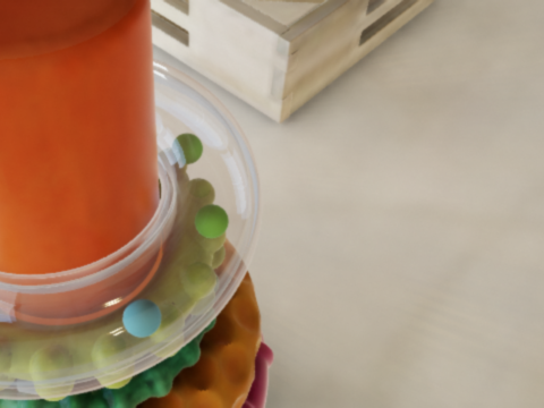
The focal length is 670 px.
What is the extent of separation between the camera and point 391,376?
272 mm

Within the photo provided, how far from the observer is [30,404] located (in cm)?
13.9

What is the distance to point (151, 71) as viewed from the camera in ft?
0.357

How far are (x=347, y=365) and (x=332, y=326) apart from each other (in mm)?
18

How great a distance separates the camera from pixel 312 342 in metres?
0.278

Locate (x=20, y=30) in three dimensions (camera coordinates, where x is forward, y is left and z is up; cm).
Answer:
(8.7, 3.3, 2.3)

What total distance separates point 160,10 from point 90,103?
290mm

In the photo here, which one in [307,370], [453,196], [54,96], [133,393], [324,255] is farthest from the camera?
[453,196]

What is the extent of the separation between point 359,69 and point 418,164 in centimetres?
7.8

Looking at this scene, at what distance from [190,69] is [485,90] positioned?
17.1 cm

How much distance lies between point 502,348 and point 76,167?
0.232m

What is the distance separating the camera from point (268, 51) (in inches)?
13.05

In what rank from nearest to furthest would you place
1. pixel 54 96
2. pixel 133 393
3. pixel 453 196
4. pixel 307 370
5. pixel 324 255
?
pixel 54 96, pixel 133 393, pixel 307 370, pixel 324 255, pixel 453 196

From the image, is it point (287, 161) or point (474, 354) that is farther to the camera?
point (287, 161)

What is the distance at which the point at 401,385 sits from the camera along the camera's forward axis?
27.0cm

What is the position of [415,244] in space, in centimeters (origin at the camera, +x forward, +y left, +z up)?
(31.6, -6.7, -1.9)

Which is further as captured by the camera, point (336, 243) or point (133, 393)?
point (336, 243)

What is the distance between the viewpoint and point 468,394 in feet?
0.885

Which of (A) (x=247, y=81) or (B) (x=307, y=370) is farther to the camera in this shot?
(A) (x=247, y=81)

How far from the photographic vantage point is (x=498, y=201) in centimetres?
33.8

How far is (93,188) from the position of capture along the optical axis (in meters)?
0.108

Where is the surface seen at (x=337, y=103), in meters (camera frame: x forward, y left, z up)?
(0.374, -0.036, 0.056)

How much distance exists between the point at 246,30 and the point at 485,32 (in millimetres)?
179
